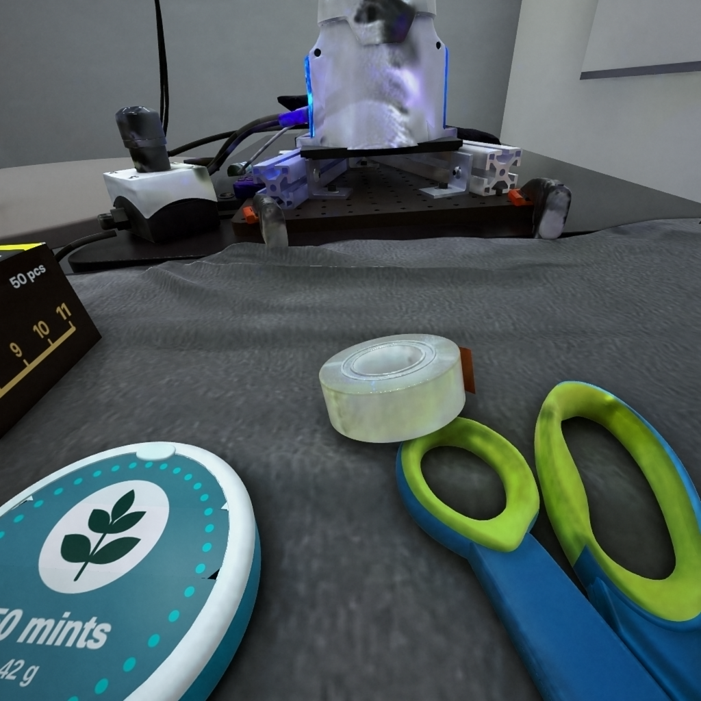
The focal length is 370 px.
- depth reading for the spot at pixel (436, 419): 0.123 metres
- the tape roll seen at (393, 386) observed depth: 0.119 metres
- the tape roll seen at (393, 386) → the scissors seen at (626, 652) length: 0.079 metres
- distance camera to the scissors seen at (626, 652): 0.078 metres
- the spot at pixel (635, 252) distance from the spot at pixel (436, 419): 0.257 metres
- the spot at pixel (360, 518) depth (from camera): 0.117 metres
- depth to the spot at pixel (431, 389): 0.120 metres
